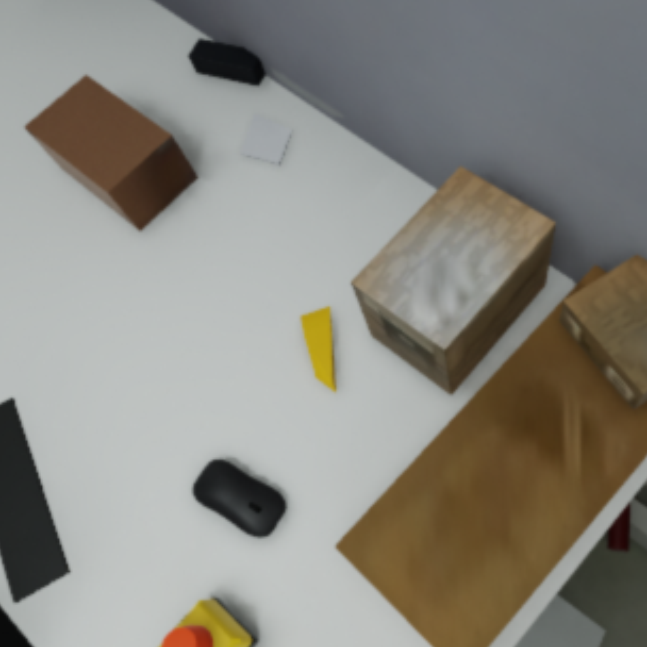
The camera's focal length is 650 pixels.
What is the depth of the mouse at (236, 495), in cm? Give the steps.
Physical size ≈ 11.3 cm
Edge pixels: (200, 472), (278, 523)
Size in pixels = √((278 − 200)² + (523 − 472)²) = 93 px
Distance = focal length × physical size / size in pixels = 650 × 11.3 / 93 = 79.0 cm
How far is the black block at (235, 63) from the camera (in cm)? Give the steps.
Physical size ≈ 12.5 cm
Edge pixels: (189, 54), (263, 69)
Size in pixels = √((263 − 189)² + (69 − 54)²) = 76 px
Distance = focal length × physical size / size in pixels = 650 × 12.5 / 76 = 106.9 cm
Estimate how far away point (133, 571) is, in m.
0.77
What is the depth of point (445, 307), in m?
0.70
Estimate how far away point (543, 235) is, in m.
0.72
